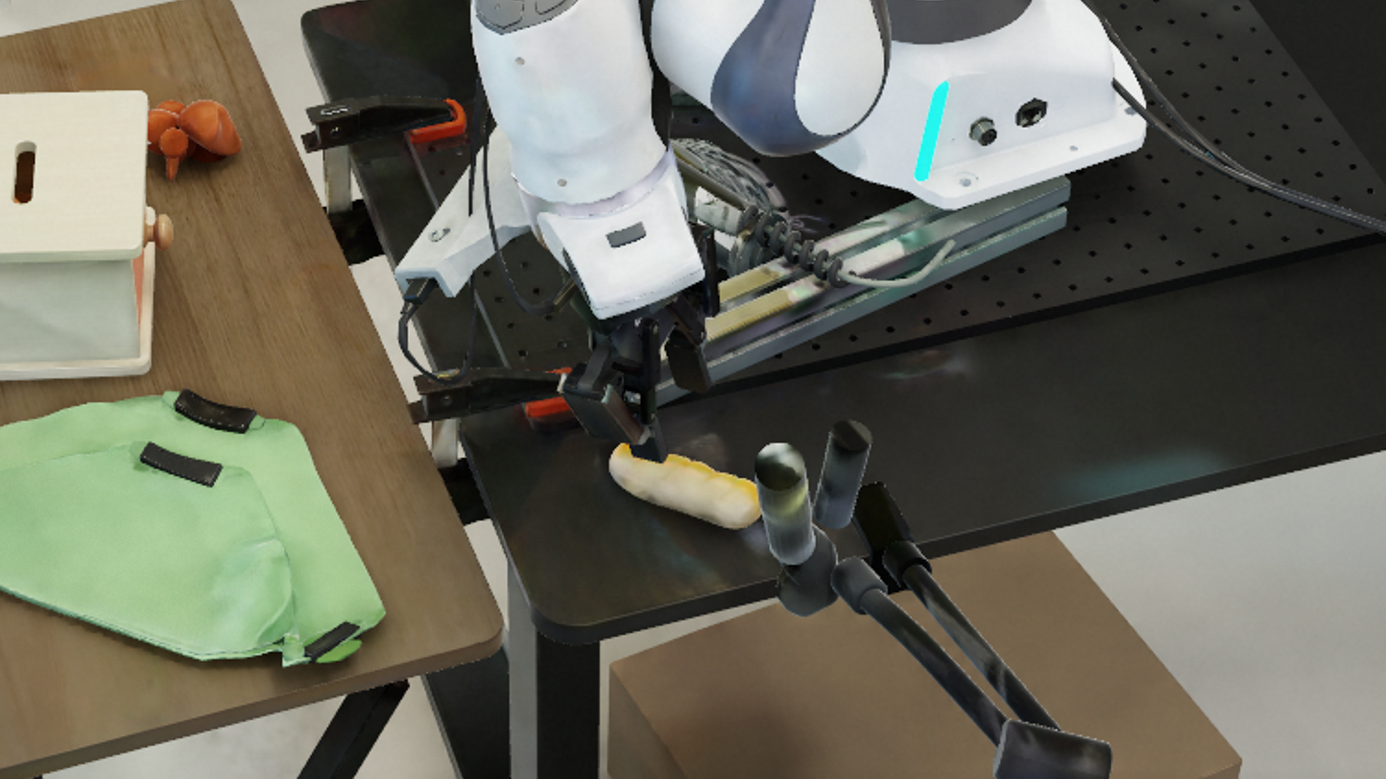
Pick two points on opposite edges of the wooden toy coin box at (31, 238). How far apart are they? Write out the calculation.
True span ≈ 18.1 cm
Endpoints: (26, 94), (36, 378)
Apparent span = sqrt((36 - 26)^2 + (378 - 94)^2) = 284 px
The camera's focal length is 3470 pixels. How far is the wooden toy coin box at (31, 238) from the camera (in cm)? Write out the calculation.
Depth = focal length * true span / apparent span = 3470 * 18.1 / 284 = 221.2 cm
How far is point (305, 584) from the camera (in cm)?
203.8
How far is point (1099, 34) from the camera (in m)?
2.203
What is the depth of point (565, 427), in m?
2.121
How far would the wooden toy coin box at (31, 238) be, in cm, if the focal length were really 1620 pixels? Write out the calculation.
Depth = focal length * true span / apparent span = 1620 * 18.1 / 284 = 103.2 cm
